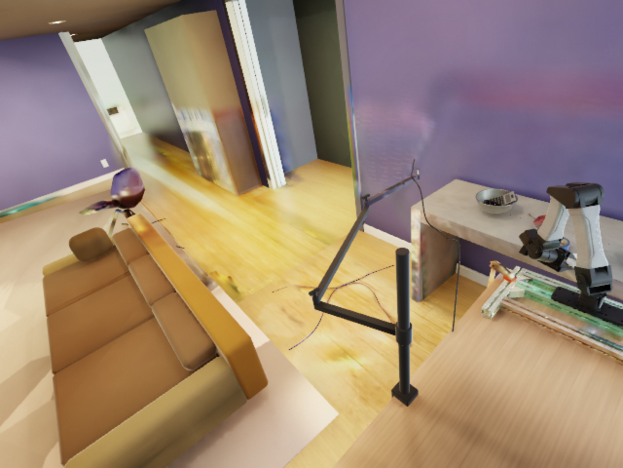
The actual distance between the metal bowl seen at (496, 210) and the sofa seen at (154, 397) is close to 1.94m.
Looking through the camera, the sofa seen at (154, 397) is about 1.60m away.
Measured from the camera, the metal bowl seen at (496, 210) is 1.68m away.
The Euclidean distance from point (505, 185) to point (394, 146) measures 0.80m.
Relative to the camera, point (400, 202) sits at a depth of 2.62m.
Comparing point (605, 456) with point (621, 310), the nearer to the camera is point (605, 456).
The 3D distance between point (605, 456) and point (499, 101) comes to 1.57m.
